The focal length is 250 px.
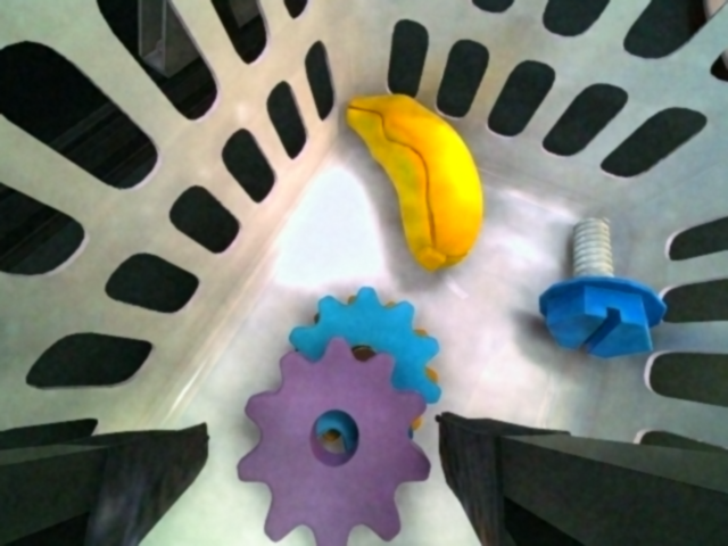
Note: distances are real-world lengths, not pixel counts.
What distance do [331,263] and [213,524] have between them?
10.1 cm

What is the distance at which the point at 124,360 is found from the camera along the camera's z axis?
0.108m

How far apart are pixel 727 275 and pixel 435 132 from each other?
102 millimetres

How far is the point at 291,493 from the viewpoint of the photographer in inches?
2.58

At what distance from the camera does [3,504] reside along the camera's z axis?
0.033 metres

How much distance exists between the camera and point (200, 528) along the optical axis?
3.40 inches

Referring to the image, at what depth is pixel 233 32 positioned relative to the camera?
5.50 inches

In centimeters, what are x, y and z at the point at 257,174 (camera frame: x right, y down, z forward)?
(-5.7, -5.3, 13.8)

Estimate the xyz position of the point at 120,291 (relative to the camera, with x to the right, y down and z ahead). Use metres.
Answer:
(-0.112, 0.009, 0.118)

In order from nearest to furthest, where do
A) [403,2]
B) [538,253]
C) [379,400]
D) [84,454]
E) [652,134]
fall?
1. [84,454]
2. [379,400]
3. [403,2]
4. [538,253]
5. [652,134]

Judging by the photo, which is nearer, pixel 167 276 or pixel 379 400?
pixel 379 400

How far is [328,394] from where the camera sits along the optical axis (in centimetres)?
7.3

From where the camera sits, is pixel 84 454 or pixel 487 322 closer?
pixel 84 454

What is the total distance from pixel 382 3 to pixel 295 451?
15.6 cm

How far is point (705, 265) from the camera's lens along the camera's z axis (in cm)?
8.4

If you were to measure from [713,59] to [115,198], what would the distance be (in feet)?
0.548

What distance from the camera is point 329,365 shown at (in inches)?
2.95
